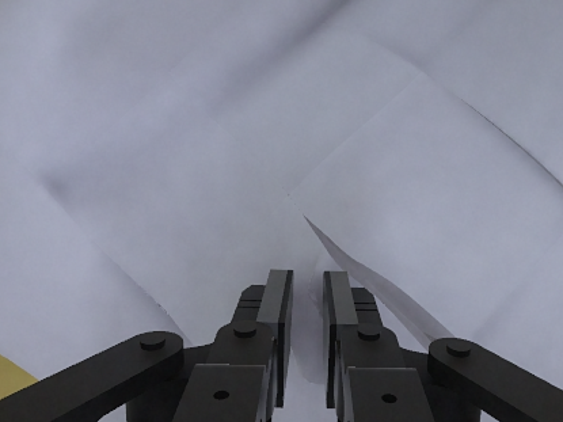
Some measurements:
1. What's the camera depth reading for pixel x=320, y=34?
231 millimetres
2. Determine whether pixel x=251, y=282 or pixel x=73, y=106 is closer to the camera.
pixel x=251, y=282
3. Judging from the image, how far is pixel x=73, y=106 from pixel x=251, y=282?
99 millimetres
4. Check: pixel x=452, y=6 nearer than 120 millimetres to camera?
no
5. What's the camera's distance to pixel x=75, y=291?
211 millimetres
